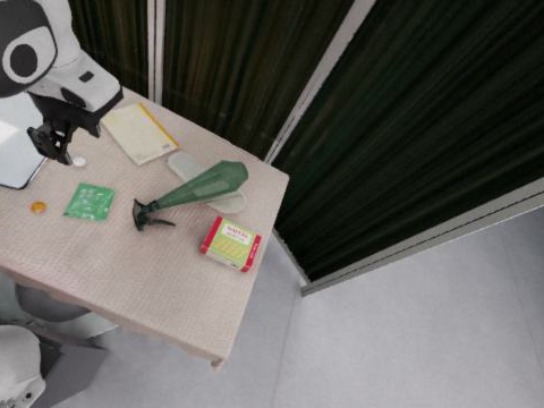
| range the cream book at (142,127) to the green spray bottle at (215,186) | 0.33 meters |
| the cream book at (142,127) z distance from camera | 0.79 meters |
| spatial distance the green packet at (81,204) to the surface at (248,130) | 0.76 meters |
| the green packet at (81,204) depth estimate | 0.62 meters |
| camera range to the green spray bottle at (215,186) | 0.71 meters |
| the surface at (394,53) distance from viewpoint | 0.75 meters |
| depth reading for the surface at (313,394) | 1.29 meters |
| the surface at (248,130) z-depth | 1.19 meters |
